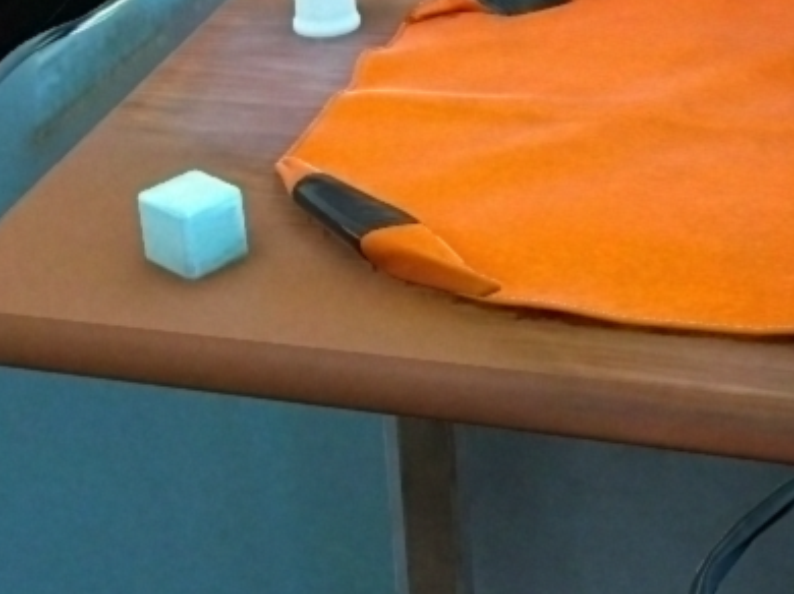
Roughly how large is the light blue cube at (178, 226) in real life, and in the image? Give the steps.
Physical size ≈ 3.3 cm
Edge pixels: (142, 232), (244, 218)
Apparent size = √((244 - 142)² + (232 - 218)²) = 103 px
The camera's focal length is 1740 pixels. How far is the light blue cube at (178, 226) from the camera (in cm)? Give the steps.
Depth = focal length · physical size / apparent size = 1740 · 3.3 / 103 = 55.7 cm
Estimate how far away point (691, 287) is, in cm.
50.9
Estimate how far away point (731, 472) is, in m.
0.876
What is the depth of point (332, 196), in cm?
56.6
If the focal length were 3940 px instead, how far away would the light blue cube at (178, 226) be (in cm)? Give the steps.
Depth = focal length · physical size / apparent size = 3940 · 3.3 / 103 = 126.2 cm
